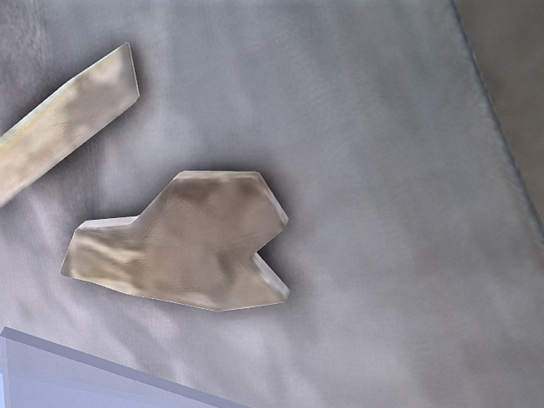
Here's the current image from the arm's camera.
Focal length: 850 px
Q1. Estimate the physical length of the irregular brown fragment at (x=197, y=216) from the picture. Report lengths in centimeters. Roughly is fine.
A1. ~5 cm

